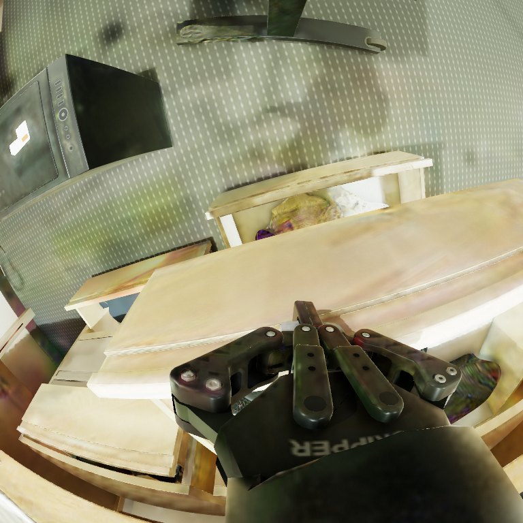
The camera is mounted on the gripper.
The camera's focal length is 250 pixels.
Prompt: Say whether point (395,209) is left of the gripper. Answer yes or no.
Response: No

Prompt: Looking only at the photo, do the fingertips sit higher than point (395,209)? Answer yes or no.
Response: No

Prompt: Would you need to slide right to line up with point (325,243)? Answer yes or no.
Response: Yes

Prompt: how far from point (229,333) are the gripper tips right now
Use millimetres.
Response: 57 millimetres

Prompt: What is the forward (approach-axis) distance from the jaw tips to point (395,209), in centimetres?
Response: 13.5 centimetres

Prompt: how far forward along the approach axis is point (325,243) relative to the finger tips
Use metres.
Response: 0.103 metres

